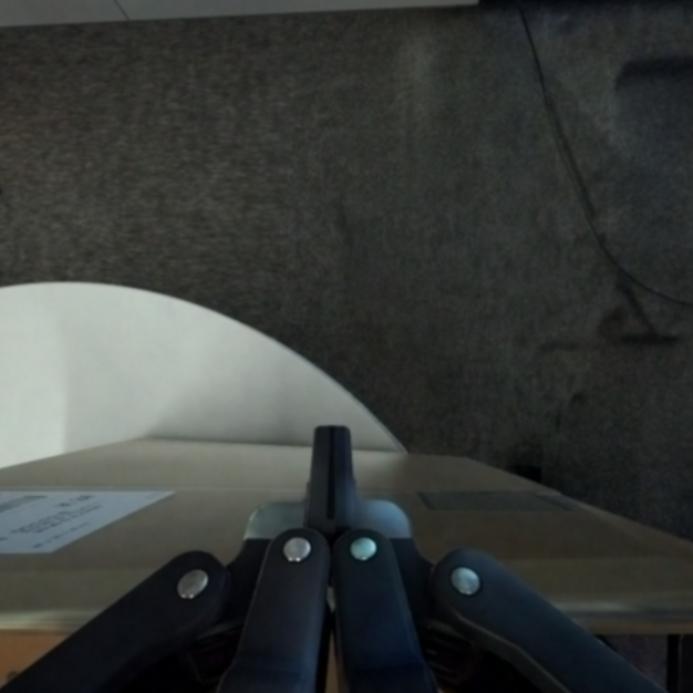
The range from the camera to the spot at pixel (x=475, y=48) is 1.32m.
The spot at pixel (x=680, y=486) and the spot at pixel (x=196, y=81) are 2.02m apart.
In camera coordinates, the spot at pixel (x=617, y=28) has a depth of 1.29m.
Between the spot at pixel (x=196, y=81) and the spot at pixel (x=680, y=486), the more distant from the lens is the spot at pixel (x=196, y=81).
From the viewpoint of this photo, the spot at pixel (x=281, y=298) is 1.29m away.
